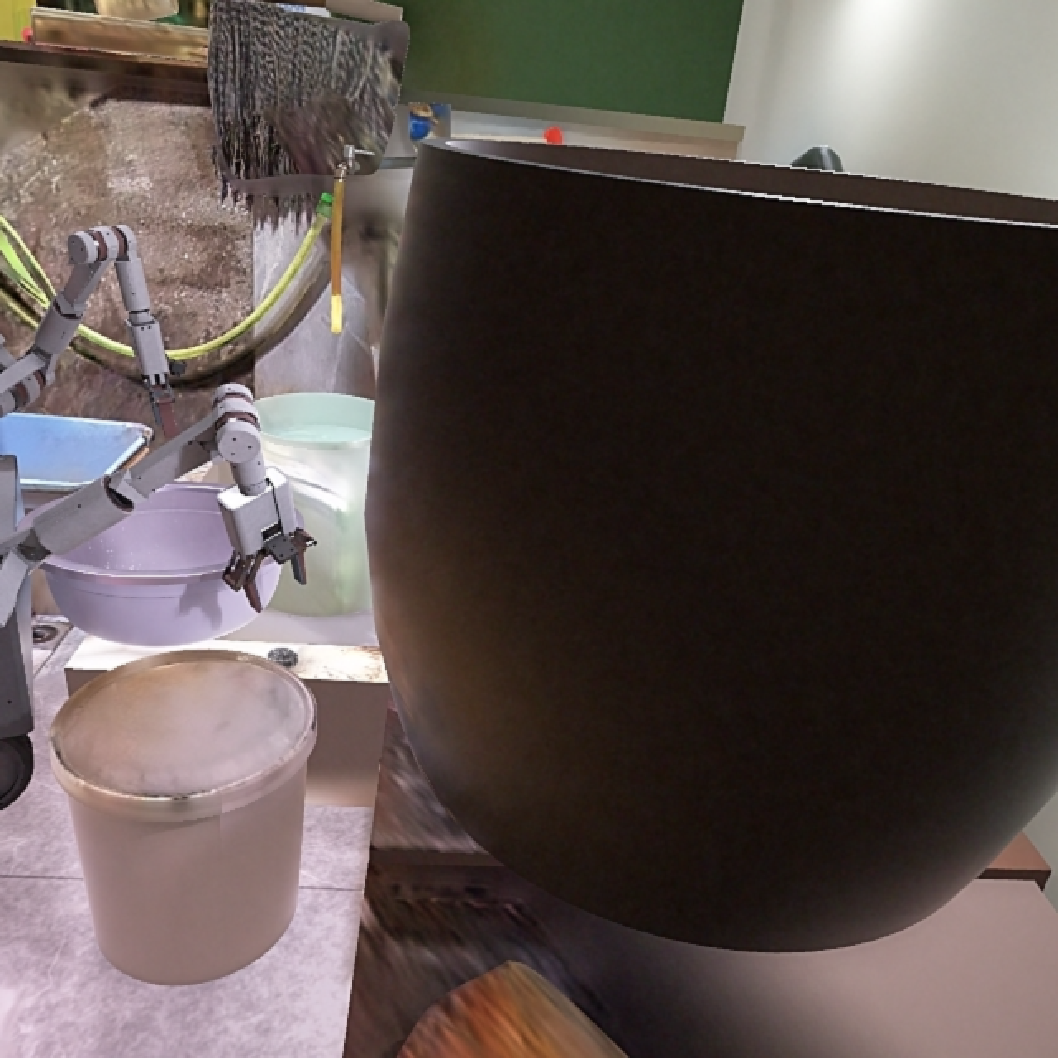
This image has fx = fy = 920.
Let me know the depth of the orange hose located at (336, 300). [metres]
1.82

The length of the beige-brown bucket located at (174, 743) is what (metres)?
0.41

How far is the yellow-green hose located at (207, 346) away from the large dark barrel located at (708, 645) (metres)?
1.71

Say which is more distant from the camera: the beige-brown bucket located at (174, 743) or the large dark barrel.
beige-brown bucket

